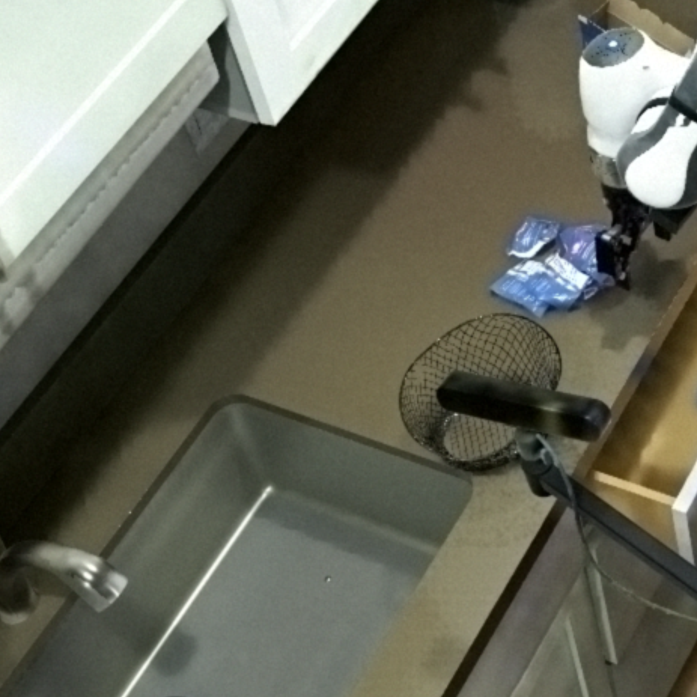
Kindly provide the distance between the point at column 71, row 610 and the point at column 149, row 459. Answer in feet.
About 0.7 feet
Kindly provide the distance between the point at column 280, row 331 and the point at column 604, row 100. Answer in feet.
About 2.0 feet
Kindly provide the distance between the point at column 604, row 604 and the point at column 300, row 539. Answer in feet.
About 1.4 feet
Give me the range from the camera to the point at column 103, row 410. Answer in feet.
About 7.5 feet
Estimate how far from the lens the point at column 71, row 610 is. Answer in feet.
About 7.0 feet
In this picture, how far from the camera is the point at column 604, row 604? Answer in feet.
About 7.6 feet
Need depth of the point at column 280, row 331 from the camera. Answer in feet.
About 7.5 feet
